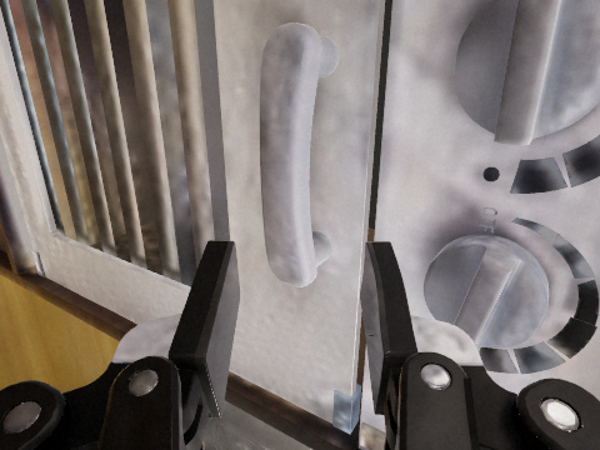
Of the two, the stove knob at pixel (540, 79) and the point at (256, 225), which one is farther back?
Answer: the point at (256, 225)
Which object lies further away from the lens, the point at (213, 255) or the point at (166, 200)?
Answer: the point at (166, 200)
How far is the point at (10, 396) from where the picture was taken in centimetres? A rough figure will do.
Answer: 6cm
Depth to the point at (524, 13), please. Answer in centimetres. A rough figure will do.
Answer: 9cm
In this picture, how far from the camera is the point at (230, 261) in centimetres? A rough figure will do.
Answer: 10cm
